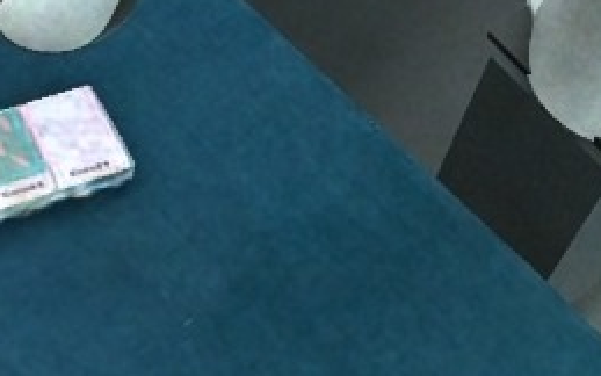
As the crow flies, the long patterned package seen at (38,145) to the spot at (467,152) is 0.43 m.
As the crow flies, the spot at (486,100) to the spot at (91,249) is 0.38 m.
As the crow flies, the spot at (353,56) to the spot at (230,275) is 0.83 m.
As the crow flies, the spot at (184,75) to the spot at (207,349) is 0.24 m.
